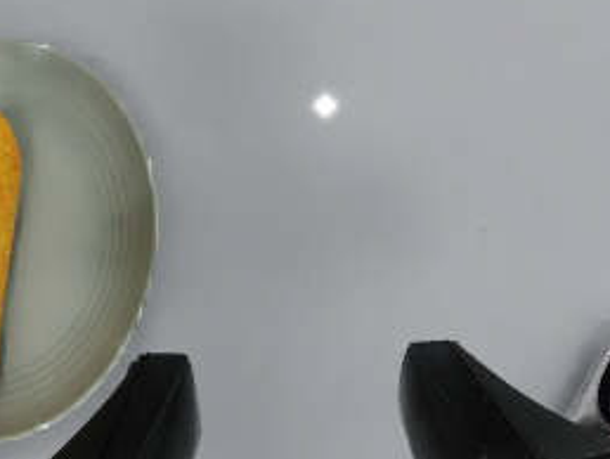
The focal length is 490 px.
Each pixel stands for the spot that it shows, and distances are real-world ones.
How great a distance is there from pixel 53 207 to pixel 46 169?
0.064 feet

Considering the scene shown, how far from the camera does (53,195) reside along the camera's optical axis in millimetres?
211

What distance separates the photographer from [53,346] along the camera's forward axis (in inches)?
7.81

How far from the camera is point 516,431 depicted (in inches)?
2.98

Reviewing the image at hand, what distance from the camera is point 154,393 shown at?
99 mm

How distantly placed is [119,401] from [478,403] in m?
0.074

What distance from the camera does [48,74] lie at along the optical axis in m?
0.209

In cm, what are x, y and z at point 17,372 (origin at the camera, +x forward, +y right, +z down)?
(19.3, -13.2, 6.3)

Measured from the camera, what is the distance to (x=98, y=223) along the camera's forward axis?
212mm

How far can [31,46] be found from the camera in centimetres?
19.8

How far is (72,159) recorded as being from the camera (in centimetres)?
21.5

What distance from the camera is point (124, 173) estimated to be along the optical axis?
21.0cm

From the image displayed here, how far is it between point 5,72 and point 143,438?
8.26 inches

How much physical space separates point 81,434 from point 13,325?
0.144 meters

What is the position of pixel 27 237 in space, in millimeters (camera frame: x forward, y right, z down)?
(205, -129, 2)

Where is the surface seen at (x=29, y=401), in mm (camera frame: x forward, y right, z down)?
(184, -122, 73)
